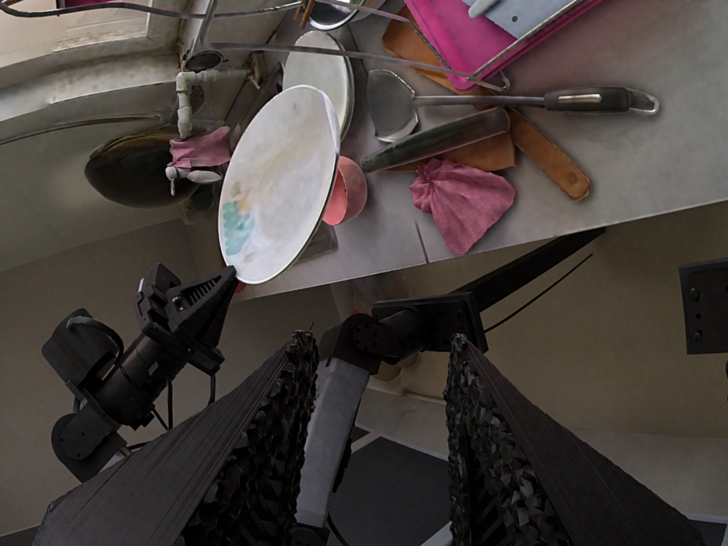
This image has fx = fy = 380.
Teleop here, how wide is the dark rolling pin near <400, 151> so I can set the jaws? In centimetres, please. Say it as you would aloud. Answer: three centimetres
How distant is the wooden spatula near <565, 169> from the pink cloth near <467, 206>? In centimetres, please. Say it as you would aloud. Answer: thirteen centimetres
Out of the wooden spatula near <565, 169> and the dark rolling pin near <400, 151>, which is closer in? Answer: the wooden spatula
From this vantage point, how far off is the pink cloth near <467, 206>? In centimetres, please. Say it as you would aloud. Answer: forty-one centimetres
